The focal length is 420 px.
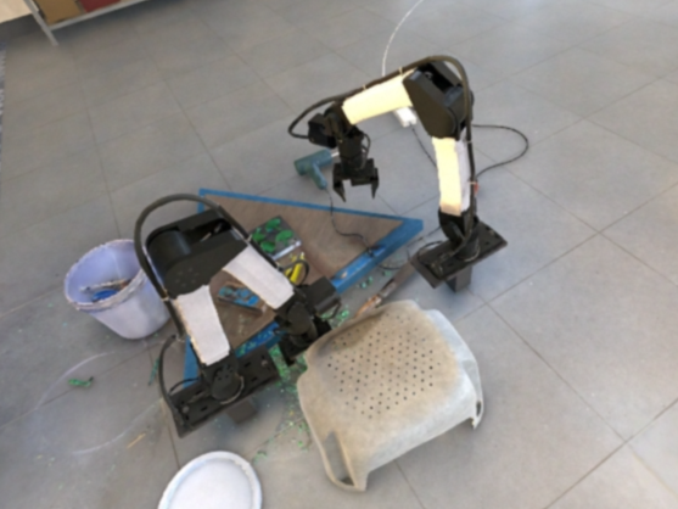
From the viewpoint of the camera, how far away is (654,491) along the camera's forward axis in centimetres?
75.3

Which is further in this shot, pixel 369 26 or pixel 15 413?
pixel 369 26

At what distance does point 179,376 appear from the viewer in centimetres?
108.3

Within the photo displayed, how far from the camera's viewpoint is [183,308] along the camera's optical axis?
0.658 metres

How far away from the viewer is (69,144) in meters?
1.955

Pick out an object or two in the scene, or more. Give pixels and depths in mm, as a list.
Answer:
- grey plastic stool (354, 434): 711 mm
- heat gun (308, 162): 1482 mm
- grey metal mould plate (279, 252): 1210 mm

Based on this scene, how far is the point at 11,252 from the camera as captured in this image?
151.7 centimetres

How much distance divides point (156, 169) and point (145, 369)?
2.946ft

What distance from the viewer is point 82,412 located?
1067 millimetres

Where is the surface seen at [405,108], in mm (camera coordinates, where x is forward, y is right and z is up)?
(1645, 267, 577)

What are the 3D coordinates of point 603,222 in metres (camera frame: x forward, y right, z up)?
(1.163, 0.754, 0.092)

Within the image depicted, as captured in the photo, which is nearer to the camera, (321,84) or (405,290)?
(405,290)

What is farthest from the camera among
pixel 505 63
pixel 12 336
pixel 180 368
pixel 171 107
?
pixel 171 107

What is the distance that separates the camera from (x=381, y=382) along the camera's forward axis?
0.757 metres

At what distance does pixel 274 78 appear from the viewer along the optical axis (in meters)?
2.058

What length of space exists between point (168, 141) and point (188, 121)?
157mm

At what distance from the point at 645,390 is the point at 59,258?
1716 mm

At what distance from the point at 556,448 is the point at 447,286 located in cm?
44.3
